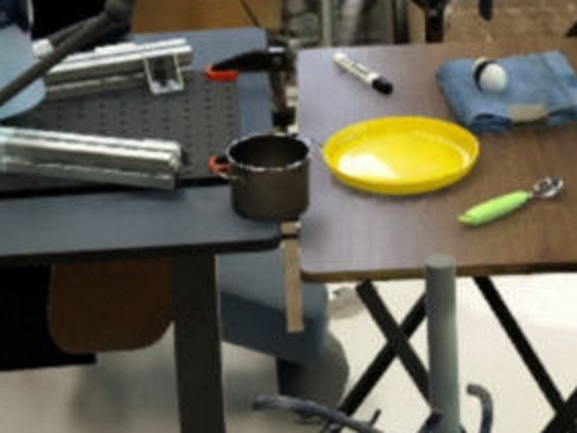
* **measured depth of the blue towel at [559, 97]:** 3.85 metres
* **the steel pot at [282, 189] depth from viewpoint:** 3.54 metres
* **the yellow plate at [380, 169] z-depth:** 3.73 metres
* **depth to the green handled spoon at [471, 218]:** 3.59 metres
* **the spot at [419, 261] distance from viewpoint:** 3.53 metres
* **the spot at [46, 220] observed depth:** 3.59 metres
* **lens-to-spot at [508, 259] distance:** 3.52 metres
